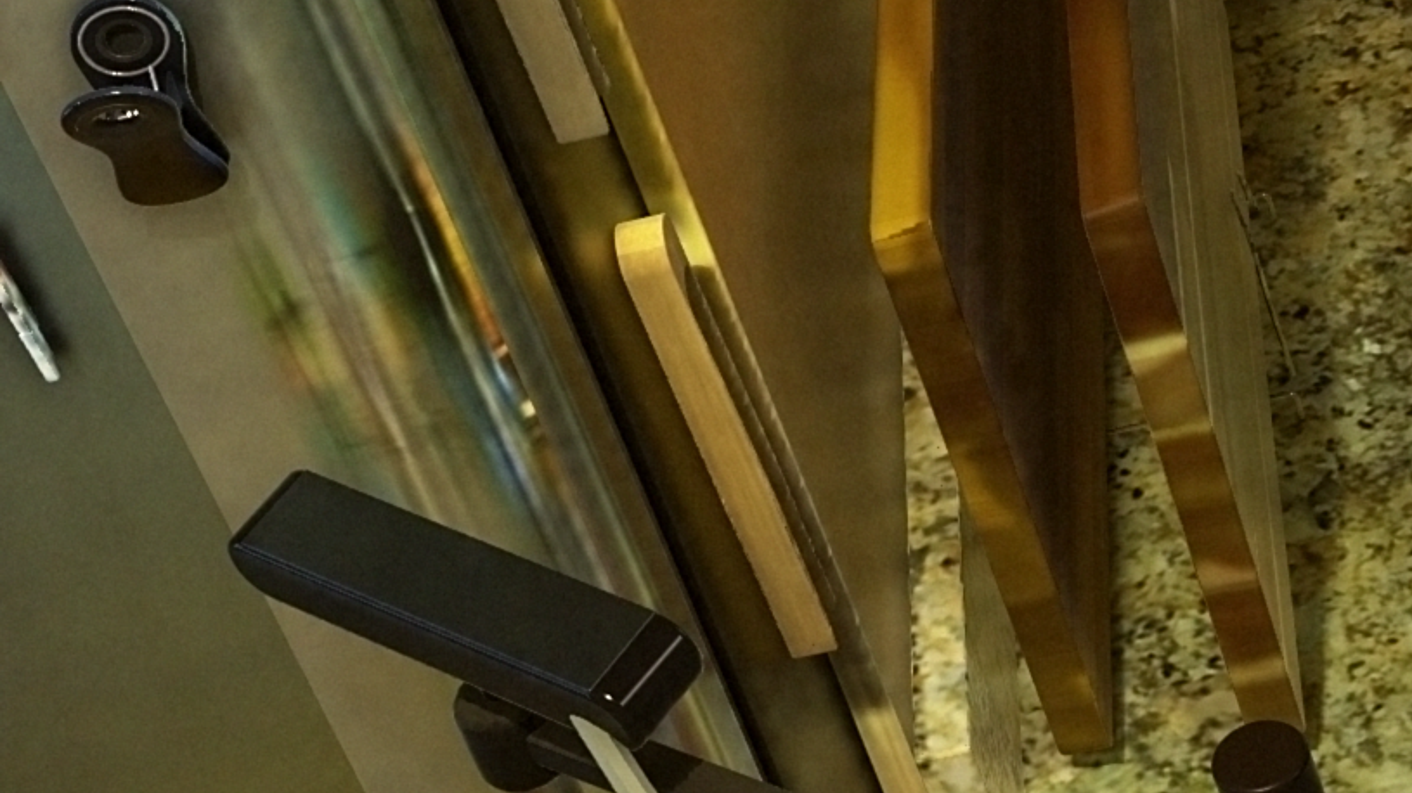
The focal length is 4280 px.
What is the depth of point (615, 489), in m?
1.425
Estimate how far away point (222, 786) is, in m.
1.466
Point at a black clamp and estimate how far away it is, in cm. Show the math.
Position in the image: (175, 163)
Endpoints: (91, 2), (171, 204)
Size in the image = sqrt((171 - 91)^2 + (204 - 2)^2) = 217 px
Actual size: about 6.8 cm
Depth = focal length * actual size / size in the image = 4280 * 6.8 / 217 = 134.1 cm
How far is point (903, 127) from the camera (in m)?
1.675
